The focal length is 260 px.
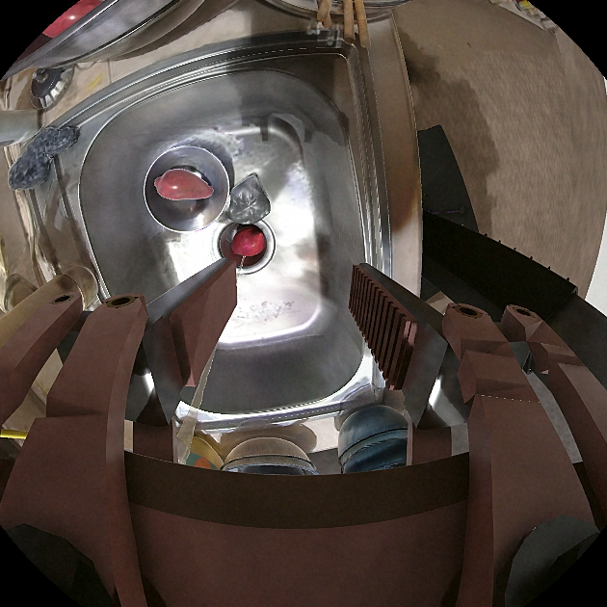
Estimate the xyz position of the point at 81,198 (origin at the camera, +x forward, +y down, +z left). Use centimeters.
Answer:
(20.4, -12.0, 25.6)

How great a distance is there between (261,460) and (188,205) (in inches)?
16.40

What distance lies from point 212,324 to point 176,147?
1.096 ft

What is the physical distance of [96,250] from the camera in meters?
0.240

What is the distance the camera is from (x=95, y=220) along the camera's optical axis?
235 mm

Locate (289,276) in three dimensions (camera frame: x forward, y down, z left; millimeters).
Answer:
(458, -49, 25)

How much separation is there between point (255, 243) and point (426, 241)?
1.430 ft

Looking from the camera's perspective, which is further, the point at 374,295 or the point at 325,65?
the point at 325,65

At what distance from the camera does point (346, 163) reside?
245 mm

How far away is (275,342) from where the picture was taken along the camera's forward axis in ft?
1.679

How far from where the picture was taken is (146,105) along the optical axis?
176 millimetres

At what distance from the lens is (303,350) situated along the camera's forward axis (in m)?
0.496

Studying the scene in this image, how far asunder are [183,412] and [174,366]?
0.414 meters

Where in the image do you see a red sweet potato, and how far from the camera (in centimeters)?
[171,183], 30.1 centimeters

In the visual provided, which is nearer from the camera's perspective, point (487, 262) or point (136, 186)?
point (136, 186)

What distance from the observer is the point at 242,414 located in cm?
39.7

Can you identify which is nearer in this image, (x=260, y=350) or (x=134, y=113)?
(x=134, y=113)

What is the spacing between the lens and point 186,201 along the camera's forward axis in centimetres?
36.3
